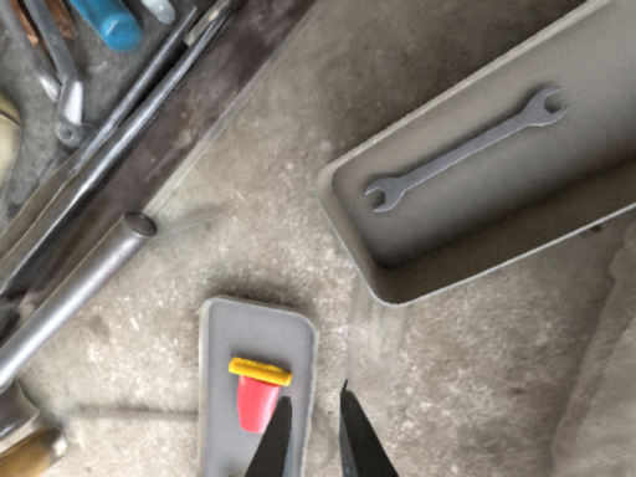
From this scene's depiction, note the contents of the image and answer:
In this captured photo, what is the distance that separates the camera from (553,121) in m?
0.129

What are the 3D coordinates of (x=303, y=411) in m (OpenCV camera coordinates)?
(-0.010, 0.122, 0.192)

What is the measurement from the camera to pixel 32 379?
266 mm

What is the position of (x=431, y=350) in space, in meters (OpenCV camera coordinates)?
(0.071, 0.070, 0.172)

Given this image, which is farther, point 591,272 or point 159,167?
point 159,167

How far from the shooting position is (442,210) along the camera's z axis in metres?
0.153

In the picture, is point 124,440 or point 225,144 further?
point 124,440

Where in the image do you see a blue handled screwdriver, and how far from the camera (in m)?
[112, 11], 0.164 m

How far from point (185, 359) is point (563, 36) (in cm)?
30.2

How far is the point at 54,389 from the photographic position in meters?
0.261

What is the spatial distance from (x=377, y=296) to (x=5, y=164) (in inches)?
11.94

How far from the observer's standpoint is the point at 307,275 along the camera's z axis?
0.184 m

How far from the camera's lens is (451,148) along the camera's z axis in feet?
0.471

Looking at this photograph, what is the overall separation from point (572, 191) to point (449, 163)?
60 mm

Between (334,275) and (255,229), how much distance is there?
6.2 cm

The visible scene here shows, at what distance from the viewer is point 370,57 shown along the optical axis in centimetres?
15.5

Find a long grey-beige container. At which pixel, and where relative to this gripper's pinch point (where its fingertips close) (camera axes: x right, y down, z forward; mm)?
[410,250], offset (56, -49, 71)

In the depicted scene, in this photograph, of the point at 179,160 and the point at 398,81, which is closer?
the point at 398,81

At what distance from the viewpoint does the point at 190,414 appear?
22.5 centimetres
